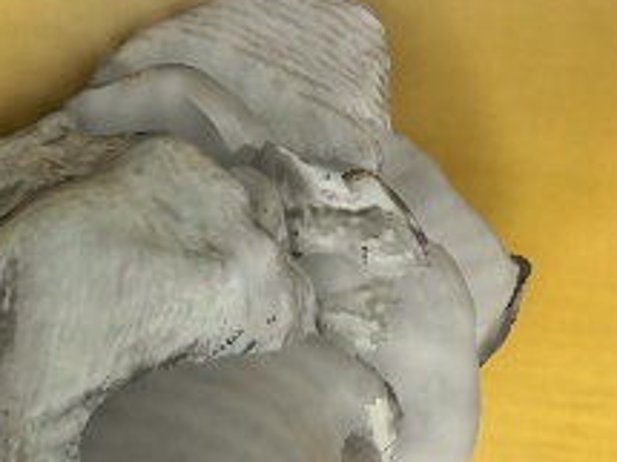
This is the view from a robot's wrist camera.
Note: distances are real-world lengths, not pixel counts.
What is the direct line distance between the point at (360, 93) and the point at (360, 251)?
approximately 1.8 inches
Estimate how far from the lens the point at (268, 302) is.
approximately 7.0 inches
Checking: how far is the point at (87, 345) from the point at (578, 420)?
approximately 7.4 inches
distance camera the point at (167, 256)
approximately 6.5 inches
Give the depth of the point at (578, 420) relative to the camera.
approximately 11.7 inches
